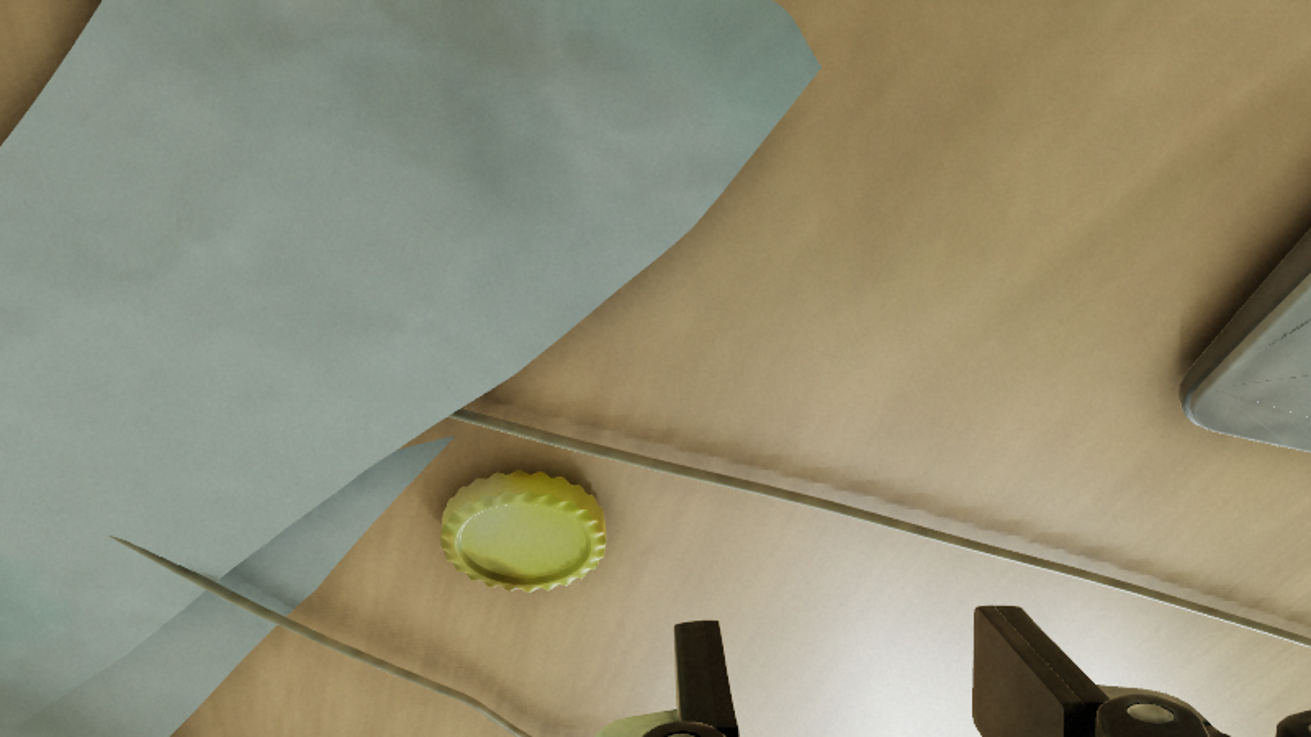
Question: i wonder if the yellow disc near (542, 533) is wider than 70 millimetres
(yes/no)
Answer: No.

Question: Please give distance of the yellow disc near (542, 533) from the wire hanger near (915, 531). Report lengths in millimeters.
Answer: 75 millimetres.

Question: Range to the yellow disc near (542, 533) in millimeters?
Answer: 199 millimetres.

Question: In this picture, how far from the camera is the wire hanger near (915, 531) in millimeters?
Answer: 207 millimetres.

